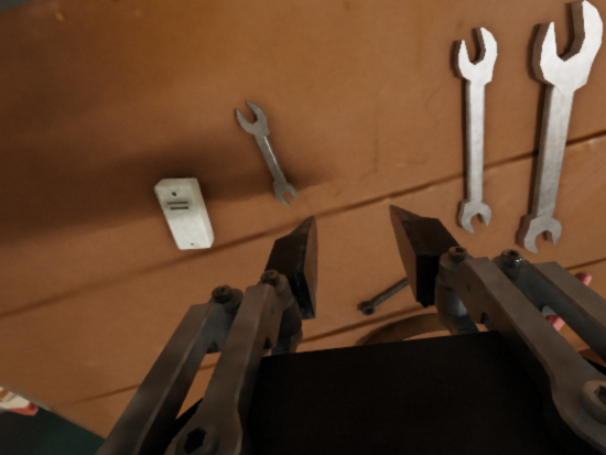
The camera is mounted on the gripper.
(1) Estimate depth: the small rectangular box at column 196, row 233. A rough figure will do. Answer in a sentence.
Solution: The distance from the camera to the small rectangular box at column 196, row 233 is 8 inches.
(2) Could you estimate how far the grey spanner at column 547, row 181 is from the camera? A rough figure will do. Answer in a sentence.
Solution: Measured from the camera, the grey spanner at column 547, row 181 is 7 inches away.
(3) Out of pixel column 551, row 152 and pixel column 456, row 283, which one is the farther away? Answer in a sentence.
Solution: Between pixel column 551, row 152 and pixel column 456, row 283, the greater distance from the camera belongs to pixel column 551, row 152.
